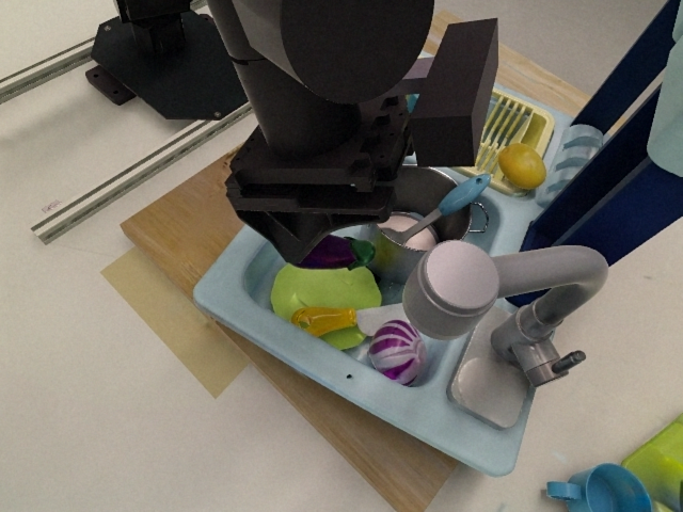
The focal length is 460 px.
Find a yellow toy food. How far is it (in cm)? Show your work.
Location: (517, 162)
Opposite edges: (504, 148), (541, 184)
Span in the image = √((541 − 504)² + (184 − 148)²) = 52 px
True span ≈ 4.8 cm
Distance = focal length × true span ÷ span in the image = 460 × 4.8 ÷ 52 = 42.5 cm
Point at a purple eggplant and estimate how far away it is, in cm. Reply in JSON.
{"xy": [344, 254], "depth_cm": 34.9}
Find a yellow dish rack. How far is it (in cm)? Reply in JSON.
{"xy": [531, 130], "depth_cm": 50.6}
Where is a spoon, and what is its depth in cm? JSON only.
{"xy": [458, 193], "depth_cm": 41.1}
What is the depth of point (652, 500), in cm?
41.3
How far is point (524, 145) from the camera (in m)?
0.431
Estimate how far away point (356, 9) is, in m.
0.146
